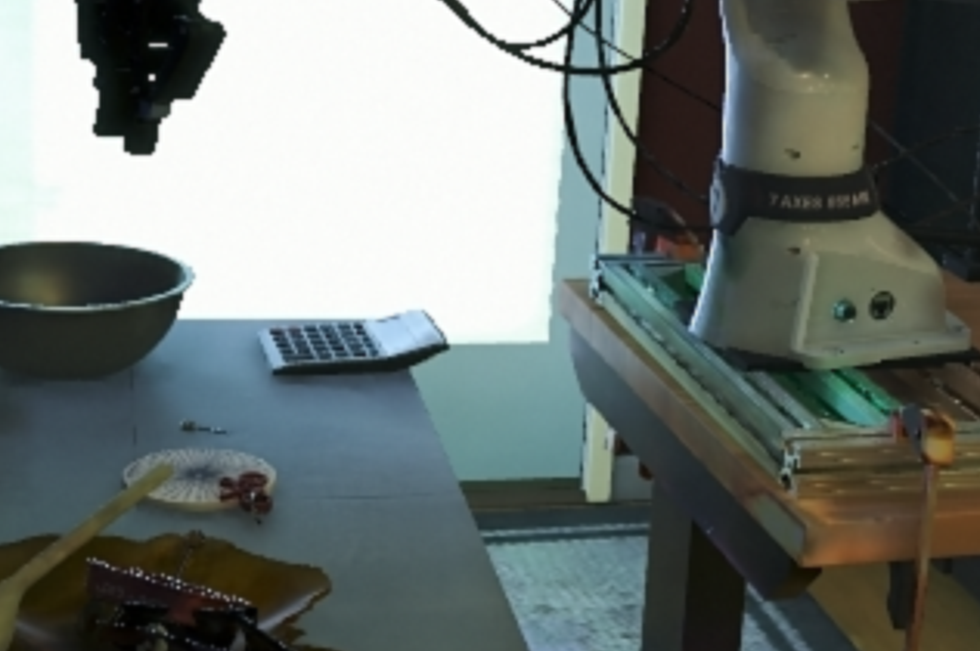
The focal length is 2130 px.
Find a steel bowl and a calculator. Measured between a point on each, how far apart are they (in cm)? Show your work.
Steel bowl: pixel (119, 314), depth ≈ 161.4 cm
Calculator: pixel (355, 345), depth ≈ 174.6 cm
Gap across the image ≈ 16.2 cm
Depth gap = 174.6 − 161.4 = 13.2 cm
Straight-line distance = √(gap across the image² + depth gap²) = √(16.2² + 13.2²) = 20.9 cm
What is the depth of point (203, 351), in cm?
175.5
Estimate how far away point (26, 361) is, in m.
1.62
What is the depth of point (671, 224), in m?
1.93
